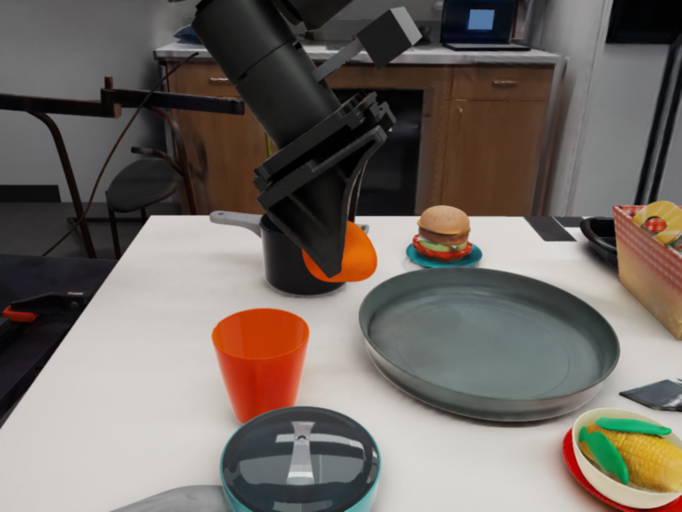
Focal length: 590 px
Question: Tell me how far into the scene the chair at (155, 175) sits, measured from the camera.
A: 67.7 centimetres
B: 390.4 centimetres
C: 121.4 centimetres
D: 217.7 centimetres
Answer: D

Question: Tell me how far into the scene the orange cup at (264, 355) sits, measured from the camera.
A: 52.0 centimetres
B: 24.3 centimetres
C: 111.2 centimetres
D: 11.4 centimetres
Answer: A

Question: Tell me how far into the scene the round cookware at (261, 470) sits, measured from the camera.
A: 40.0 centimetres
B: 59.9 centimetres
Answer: A

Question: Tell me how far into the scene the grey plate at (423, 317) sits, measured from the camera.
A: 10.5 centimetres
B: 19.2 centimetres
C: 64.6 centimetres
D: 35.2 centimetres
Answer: C

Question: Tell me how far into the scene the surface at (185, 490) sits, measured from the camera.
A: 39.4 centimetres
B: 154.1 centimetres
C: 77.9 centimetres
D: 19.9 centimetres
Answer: A

